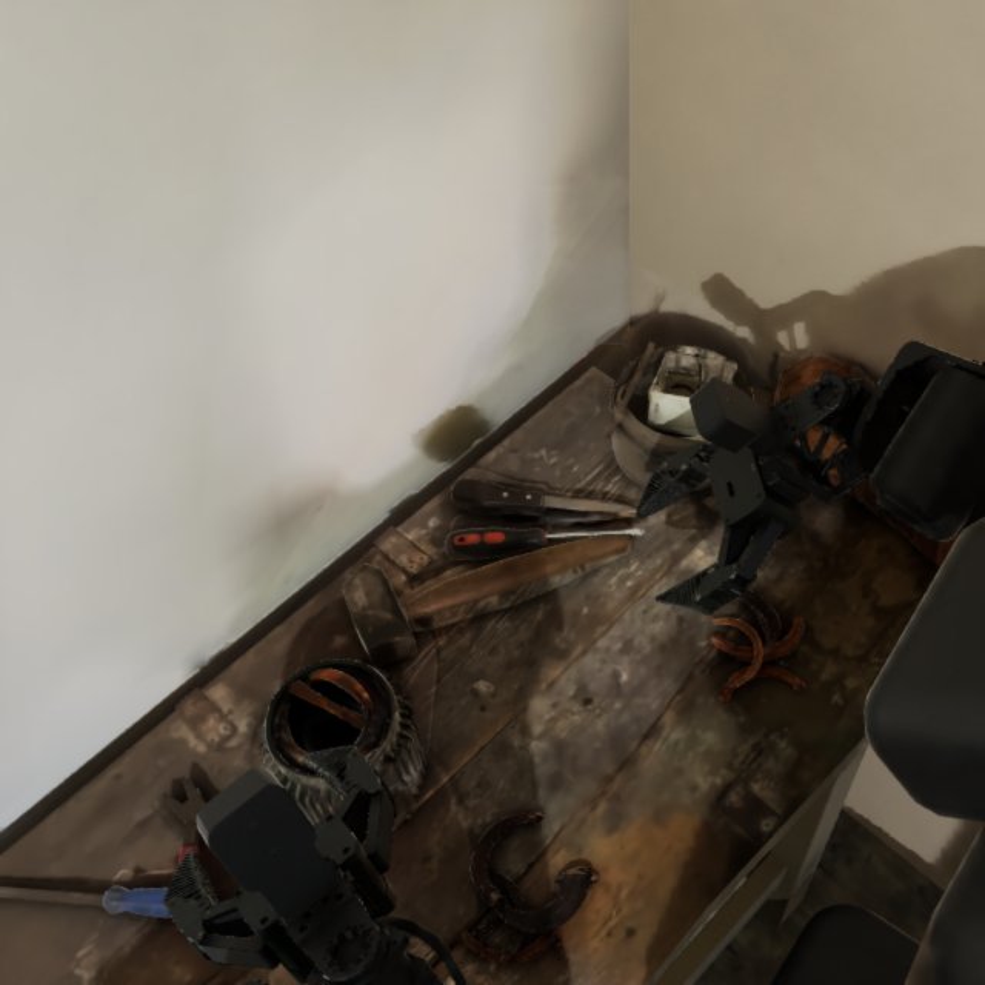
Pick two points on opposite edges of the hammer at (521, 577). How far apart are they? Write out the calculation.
Actual size ~ 24.3 cm
Opposite edges: (409, 615), (629, 542)
Apparent size = sqrt((629 - 409)**2 + (615 - 542)**2) = 232 px
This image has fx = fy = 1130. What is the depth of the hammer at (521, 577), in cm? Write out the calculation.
Depth = focal length * actual size / apparent size = 1130 * 24.3 / 232 = 118.4 cm
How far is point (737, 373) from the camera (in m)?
1.23
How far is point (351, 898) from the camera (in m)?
0.61
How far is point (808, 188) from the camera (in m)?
1.14
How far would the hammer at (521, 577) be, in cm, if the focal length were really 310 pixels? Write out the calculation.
Depth = focal length * actual size / apparent size = 310 * 24.3 / 232 = 32.5 cm
